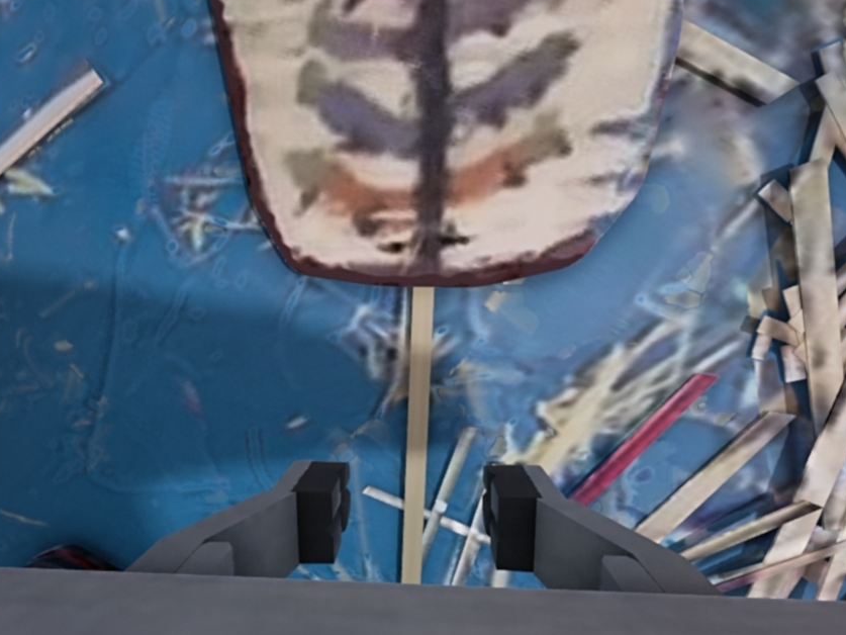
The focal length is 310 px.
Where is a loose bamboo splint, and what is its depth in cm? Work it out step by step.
Location: (823, 342)
Endpoints: (806, 163), (826, 418)
Size in pixels = sqrt((826 - 806)^2 + (418 - 163)^2) = 256 px
Actual size ≈ 9.9 cm
Distance from the camera = focal length * actual size / size in pixels = 310 * 9.9 / 256 = 12.0 cm
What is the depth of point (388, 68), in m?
0.12
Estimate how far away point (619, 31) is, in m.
0.11
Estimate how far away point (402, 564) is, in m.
0.14
